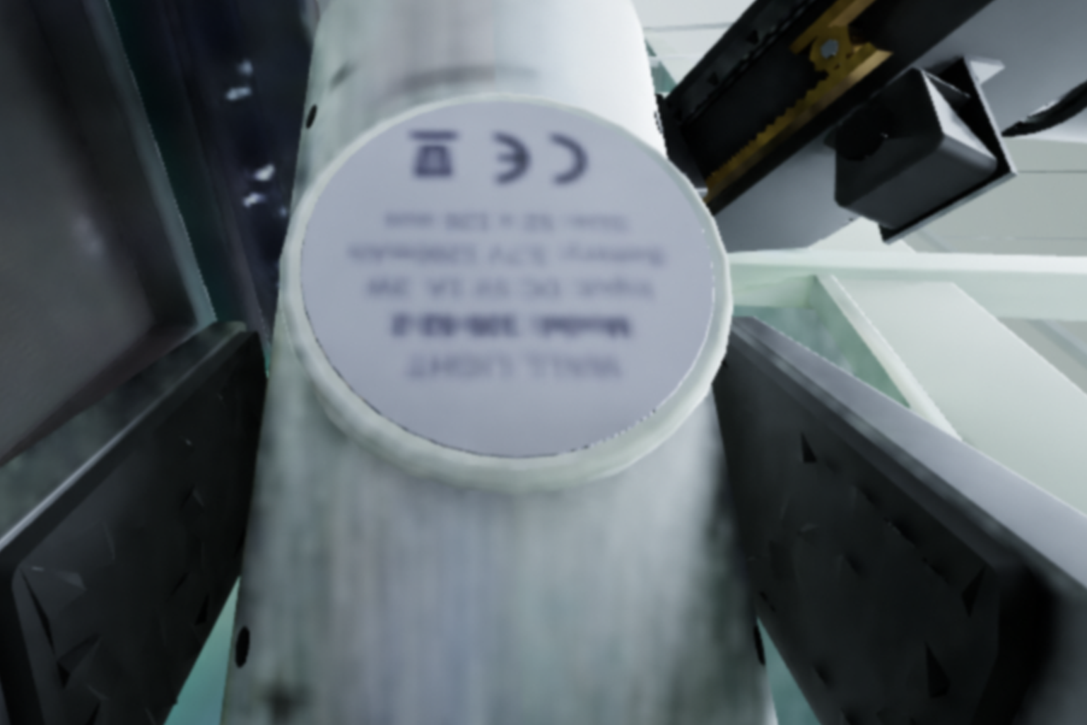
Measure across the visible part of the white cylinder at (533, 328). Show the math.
True size ≈ 3.7 cm
Endpoints: (273, 328), (729, 328)
Size in pixels = 729 − 273 = 456 px
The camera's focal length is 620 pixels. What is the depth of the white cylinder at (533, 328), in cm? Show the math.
Depth = focal length × true size / size in pixels = 620 × 3.7 / 456 = 5.0 cm
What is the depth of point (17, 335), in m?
0.262
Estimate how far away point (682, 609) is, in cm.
4.7
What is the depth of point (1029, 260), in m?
0.494
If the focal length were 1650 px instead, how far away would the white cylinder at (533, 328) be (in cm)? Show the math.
Depth = focal length × true size / size in pixels = 1650 × 3.7 / 456 = 13.4 cm
